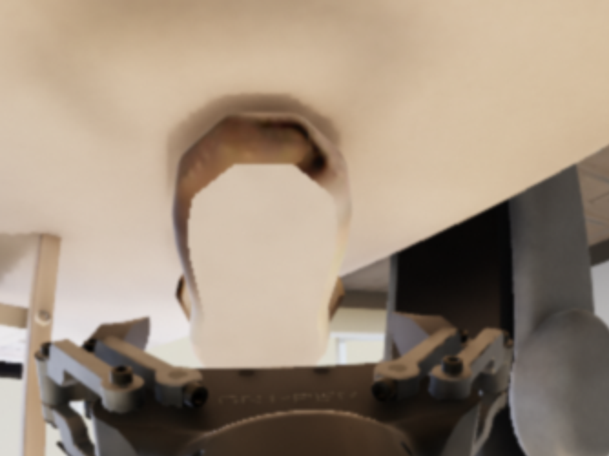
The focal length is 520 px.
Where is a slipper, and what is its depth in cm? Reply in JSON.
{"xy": [290, 217], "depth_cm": 23.7}
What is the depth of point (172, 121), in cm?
23.0
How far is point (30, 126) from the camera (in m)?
0.23
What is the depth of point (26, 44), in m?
0.18
